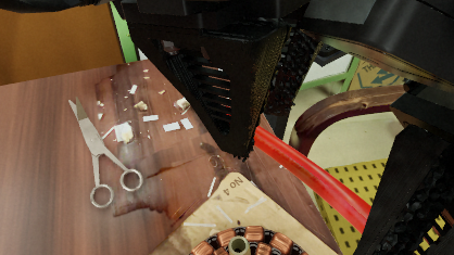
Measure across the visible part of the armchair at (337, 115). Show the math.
True span ≈ 23.5 cm
Endpoints: (289, 141), (395, 84)
Span in pixels = √((395 - 289)² + (141 - 84)²) = 120 px
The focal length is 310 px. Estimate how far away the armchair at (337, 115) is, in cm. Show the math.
Depth = focal length × true span / span in pixels = 310 × 23.5 / 120 = 60.7 cm
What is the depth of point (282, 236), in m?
0.29
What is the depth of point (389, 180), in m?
0.11
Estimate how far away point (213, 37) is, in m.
0.10
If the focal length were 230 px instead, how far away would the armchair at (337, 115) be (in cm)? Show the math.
Depth = focal length × true span / span in pixels = 230 × 23.5 / 120 = 45.0 cm
